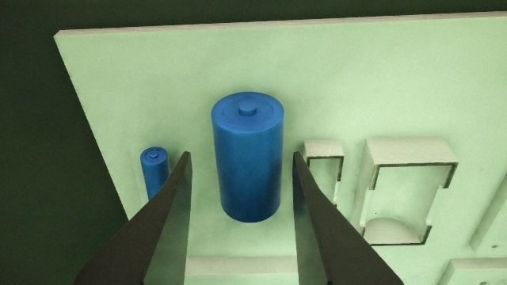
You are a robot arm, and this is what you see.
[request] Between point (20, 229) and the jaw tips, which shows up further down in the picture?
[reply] point (20, 229)
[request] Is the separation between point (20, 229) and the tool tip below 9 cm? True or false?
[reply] false
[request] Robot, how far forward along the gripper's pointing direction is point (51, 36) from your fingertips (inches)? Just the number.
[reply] 1.0
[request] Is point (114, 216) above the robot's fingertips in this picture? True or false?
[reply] false
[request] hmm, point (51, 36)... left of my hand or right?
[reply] left
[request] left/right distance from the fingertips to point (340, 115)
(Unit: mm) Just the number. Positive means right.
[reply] 48
